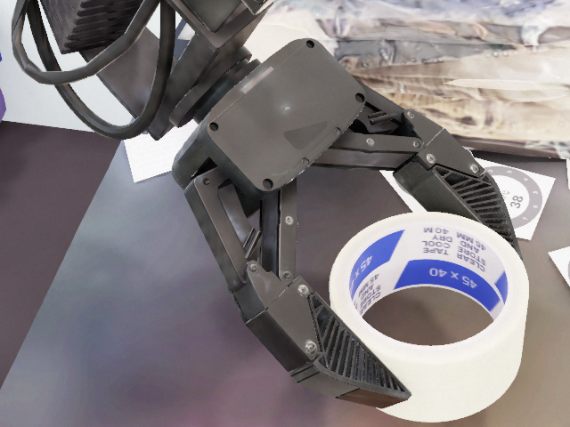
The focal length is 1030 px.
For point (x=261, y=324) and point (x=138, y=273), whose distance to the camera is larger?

point (x=138, y=273)

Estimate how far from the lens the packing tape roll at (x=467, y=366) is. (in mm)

452

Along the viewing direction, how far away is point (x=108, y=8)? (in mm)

483

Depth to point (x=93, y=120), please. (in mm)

512

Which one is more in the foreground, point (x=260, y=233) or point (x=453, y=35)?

point (x=260, y=233)

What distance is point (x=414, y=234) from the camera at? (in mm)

509

